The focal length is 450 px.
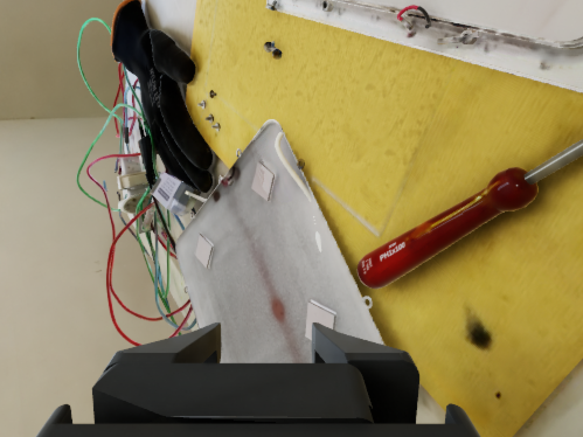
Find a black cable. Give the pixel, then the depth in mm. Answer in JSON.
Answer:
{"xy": [146, 145], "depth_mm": 462}

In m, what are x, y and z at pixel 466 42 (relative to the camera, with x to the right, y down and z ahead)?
(0.073, -0.074, 0.188)

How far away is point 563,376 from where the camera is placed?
0.615ft

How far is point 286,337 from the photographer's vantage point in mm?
318

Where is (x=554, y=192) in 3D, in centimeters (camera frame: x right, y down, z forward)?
(10.2, -1.0, 17.7)

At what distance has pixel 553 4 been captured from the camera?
0.161 meters

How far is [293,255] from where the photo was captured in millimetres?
308

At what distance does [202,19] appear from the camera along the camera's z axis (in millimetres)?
371

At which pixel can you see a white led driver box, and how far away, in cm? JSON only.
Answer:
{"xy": [166, 192], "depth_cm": 43.3}

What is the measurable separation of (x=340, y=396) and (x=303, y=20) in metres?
0.232

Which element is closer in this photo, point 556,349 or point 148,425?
point 148,425

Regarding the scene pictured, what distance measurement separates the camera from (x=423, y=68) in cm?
21.3

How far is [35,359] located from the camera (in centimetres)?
58.5

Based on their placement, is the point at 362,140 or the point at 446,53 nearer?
the point at 446,53

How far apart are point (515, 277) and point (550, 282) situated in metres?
0.014

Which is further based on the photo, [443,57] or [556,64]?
[443,57]

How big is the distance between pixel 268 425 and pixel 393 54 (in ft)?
0.615

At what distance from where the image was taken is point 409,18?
8.36 inches

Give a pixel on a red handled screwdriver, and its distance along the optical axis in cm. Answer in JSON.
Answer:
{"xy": [391, 264], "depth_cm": 22.6}

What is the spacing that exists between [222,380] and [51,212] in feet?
2.735

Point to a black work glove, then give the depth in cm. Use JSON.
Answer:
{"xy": [181, 152], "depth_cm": 42.9}
